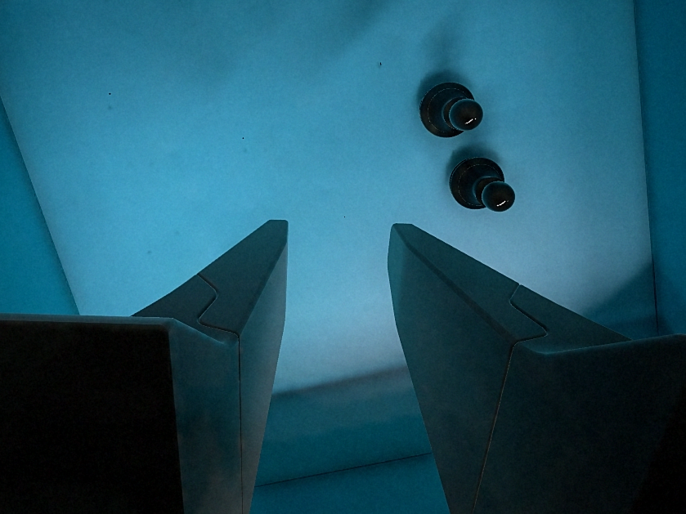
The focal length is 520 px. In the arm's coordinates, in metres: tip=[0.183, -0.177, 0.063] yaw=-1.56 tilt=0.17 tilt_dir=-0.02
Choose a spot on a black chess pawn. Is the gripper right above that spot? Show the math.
Black chess pawn: pixel (445, 121)
Spot straight below the gripper: (324, 191)
Offset right in the image ≈ 0.032 m
Offset up in the image ≈ 0.024 m
Image right, in the arm's axes = (cos(yaw), sin(yaw)) = (cos(-1.56), sin(-1.56)) = (0.011, -1.000)
Image up, in the arm's axes = (-sin(yaw), cos(yaw)) = (1.000, 0.011)
Move = offset right × image right + offset up × image up = 0.032 × (0.011, -1.000) + 0.024 × (1.000, 0.011) = (0.024, -0.032) m
Target = tip + move = (0.183, -0.177) + (0.024, -0.032) = (0.207, -0.209) m
Distance to move = √(0.024² + (-0.032)²) = 0.040 m
Lined up (within 0.02 m)? 0.040 ≥ 0.02, so no
